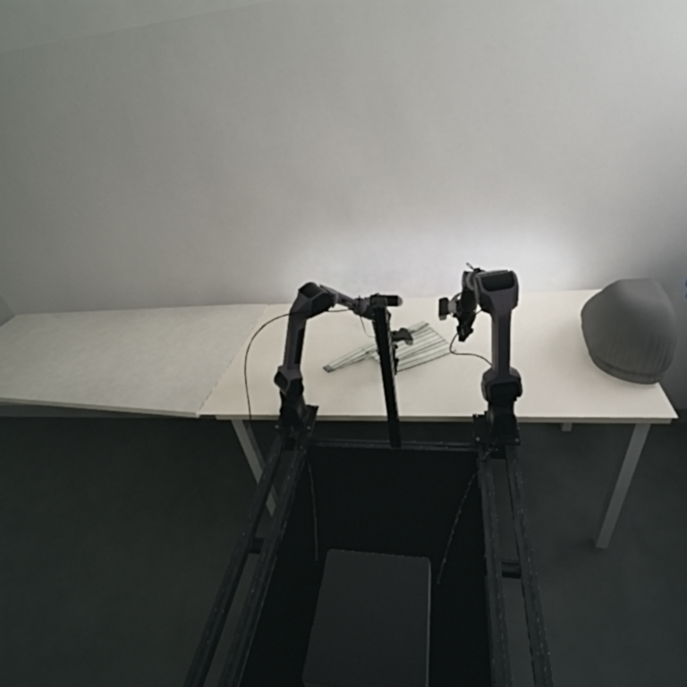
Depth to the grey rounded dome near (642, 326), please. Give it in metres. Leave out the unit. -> 1.30
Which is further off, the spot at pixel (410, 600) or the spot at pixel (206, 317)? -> spot at pixel (206, 317)
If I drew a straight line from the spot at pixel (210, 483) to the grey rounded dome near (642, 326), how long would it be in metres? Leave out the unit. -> 1.96
